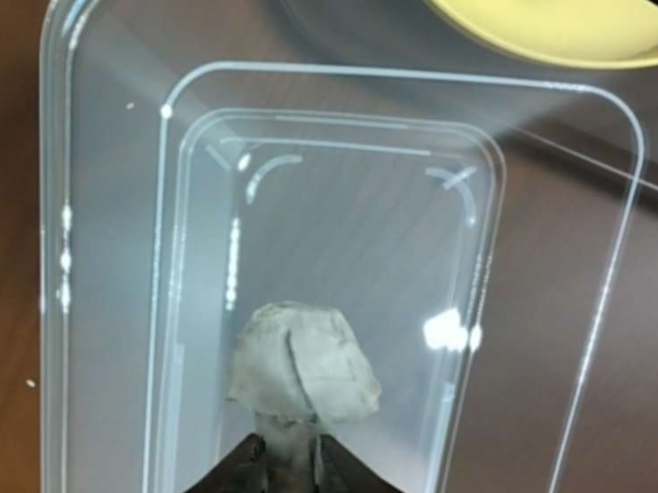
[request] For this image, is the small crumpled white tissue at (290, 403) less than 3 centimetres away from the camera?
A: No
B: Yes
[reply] A
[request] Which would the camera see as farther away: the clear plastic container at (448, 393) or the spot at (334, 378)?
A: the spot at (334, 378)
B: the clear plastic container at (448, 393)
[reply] B
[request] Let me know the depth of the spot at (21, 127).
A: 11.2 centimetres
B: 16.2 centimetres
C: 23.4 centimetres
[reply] B
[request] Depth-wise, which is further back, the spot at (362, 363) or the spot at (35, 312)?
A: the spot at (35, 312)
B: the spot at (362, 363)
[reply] A
